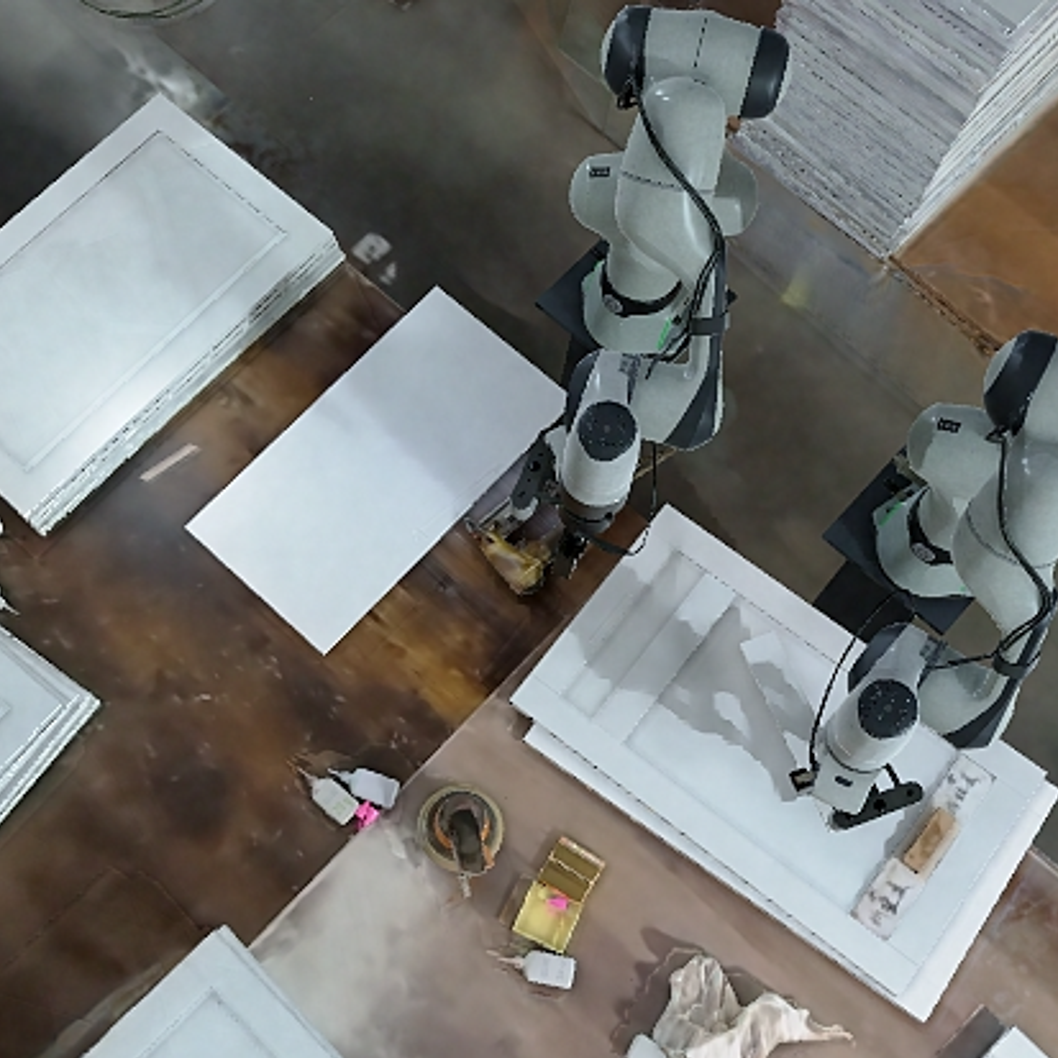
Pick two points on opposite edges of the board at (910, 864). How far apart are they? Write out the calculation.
Real size: about 28.9 cm
Opposite edges: (866, 929), (979, 766)
Size in pixels = sqrt((979 - 866)^2 + (929 - 766)^2) = 198 px
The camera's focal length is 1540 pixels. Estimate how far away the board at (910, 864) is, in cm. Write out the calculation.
Depth = focal length * real size / size in pixels = 1540 * 28.9 / 198 = 224.8 cm
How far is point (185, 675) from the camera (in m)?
2.251
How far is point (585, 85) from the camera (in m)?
3.634
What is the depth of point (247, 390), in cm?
241.2
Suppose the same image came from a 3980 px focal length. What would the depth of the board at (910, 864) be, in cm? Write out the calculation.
Depth = focal length * real size / size in pixels = 3980 * 28.9 / 198 = 580.9 cm
